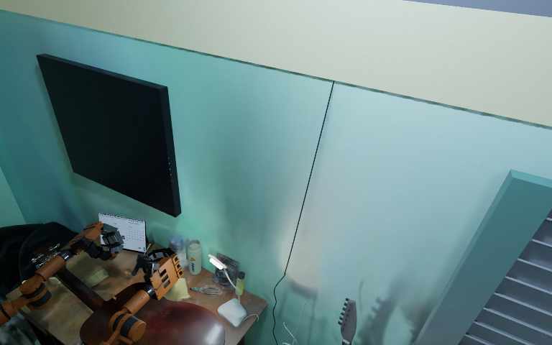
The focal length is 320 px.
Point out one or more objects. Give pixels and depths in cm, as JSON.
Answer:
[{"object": "pale green bottle", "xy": [195, 264], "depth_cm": 164.6}, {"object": "dark electric guitar", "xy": [348, 323], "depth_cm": 117.8}, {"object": "white rounded square slab", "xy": [233, 306], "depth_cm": 152.2}]

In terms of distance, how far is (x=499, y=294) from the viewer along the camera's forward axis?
3.206ft

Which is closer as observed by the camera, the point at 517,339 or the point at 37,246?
the point at 517,339

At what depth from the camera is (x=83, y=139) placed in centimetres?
161.5

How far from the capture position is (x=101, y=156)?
5.281 ft

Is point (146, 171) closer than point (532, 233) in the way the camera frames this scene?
No

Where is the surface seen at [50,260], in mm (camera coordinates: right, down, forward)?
(-858, 335, 1229)

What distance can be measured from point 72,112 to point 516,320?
1.95 meters

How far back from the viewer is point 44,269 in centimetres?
119.6

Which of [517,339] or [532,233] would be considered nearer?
[532,233]

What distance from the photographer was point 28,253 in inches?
82.53

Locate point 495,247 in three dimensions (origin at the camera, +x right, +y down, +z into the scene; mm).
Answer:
(619, 212, 910)

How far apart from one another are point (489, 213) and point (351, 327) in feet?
2.02

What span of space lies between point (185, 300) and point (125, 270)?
384mm

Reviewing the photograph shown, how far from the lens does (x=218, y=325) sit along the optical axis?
132.9 centimetres

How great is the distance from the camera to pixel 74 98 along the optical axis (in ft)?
4.88

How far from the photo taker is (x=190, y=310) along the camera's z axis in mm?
1374

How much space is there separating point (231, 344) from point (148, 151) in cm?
91.9
